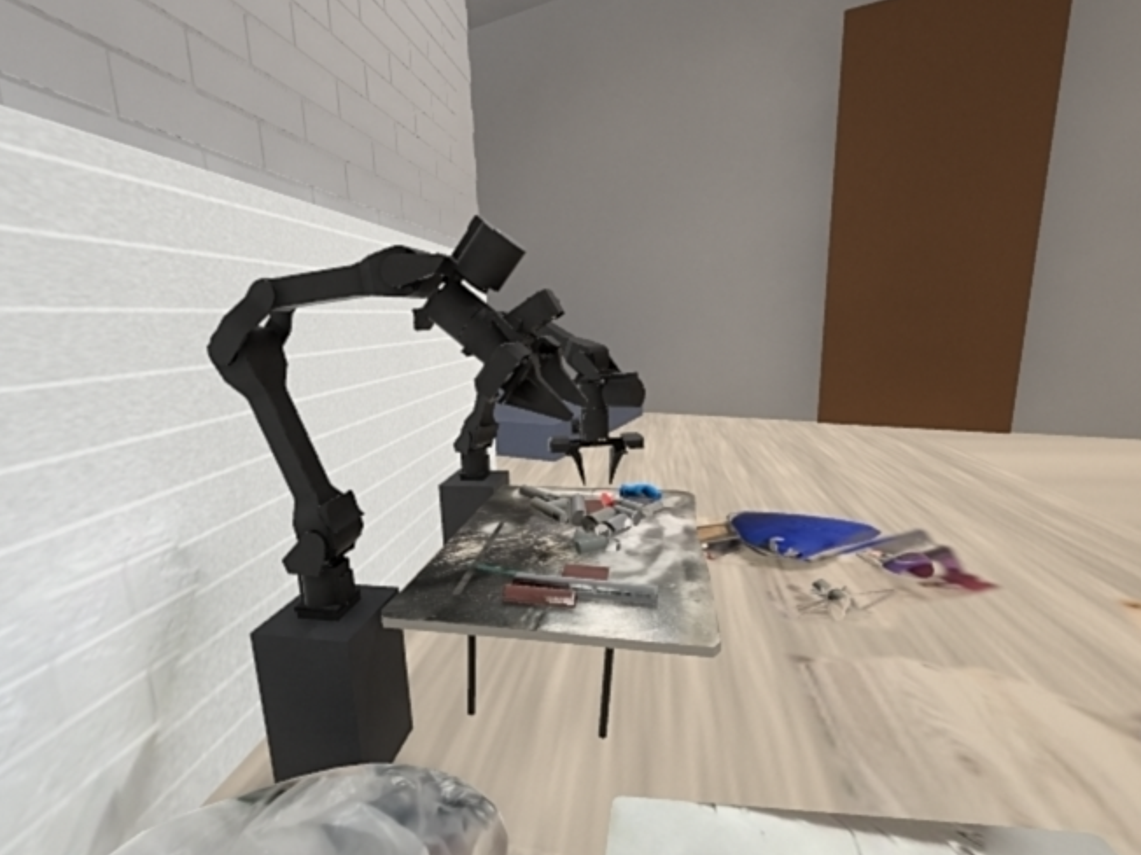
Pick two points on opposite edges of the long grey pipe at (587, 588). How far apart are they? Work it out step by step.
Actual size ≈ 20.2 cm
Edges: (513, 581), (657, 595)
Size in pixels = √((657 - 513)² + (595 - 581)²) = 145 px
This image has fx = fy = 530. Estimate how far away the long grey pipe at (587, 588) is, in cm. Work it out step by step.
Distance = focal length · actual size / size in pixels = 530 · 20.2 / 145 = 73.8 cm
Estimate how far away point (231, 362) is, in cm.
65.3
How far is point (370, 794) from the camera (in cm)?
61.6
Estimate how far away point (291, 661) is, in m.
0.69
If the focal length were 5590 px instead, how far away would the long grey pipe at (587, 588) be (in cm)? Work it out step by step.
Distance = focal length · actual size / size in pixels = 5590 · 20.2 / 145 = 778.7 cm
